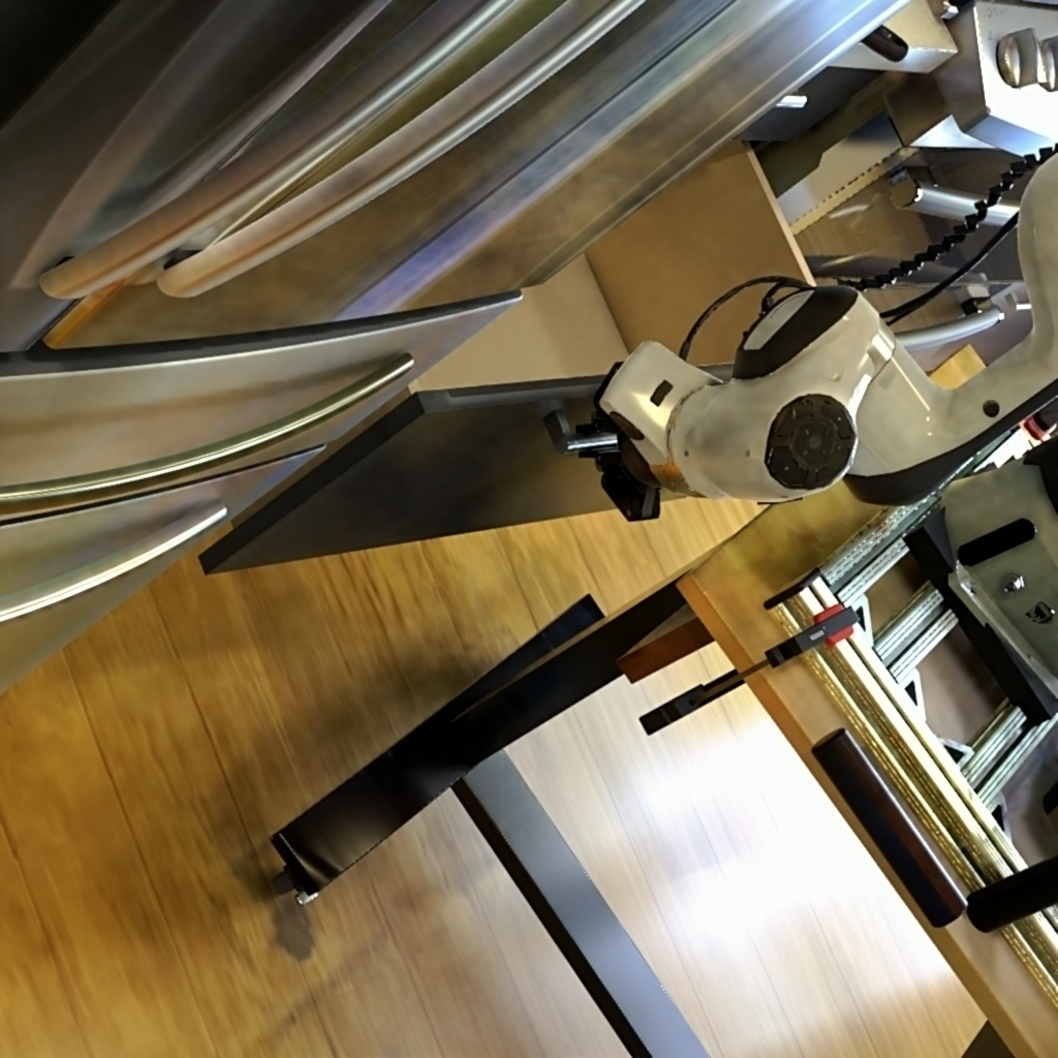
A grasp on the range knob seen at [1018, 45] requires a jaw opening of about 0.05 m.
